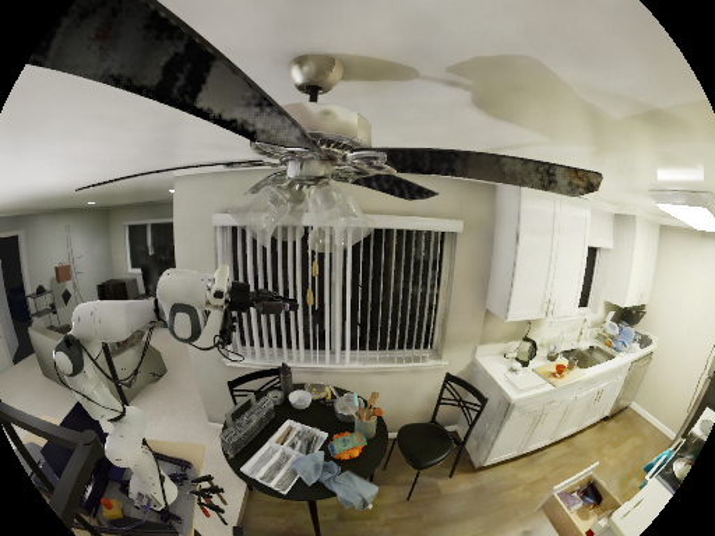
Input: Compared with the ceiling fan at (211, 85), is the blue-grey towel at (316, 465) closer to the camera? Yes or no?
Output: no
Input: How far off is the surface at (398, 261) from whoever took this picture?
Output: 80.1 inches
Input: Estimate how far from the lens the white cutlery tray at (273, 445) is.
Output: 49.8 inches
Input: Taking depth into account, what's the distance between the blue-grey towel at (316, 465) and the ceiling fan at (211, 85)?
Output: 59.8 inches
